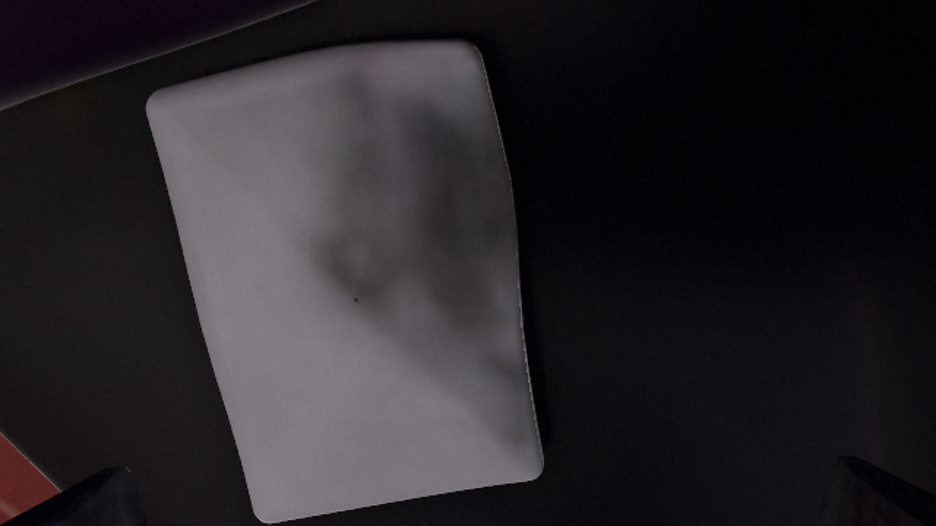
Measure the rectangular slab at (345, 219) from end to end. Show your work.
Actual span ~ 13.5 cm
Edge pixels: (306, 51), (411, 497)
Span in the image = sqrt((411 - 306)**2 + (497 - 51)**2) = 458 px
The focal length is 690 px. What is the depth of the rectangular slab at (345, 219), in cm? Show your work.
Depth = focal length * actual span / span in the image = 690 * 13.5 / 458 = 20.3 cm
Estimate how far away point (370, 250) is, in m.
0.195
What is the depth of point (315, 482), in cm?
21.1
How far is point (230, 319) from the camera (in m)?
0.197
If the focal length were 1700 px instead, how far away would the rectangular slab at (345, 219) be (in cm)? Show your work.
Depth = focal length * actual span / span in the image = 1700 * 13.5 / 458 = 50.1 cm
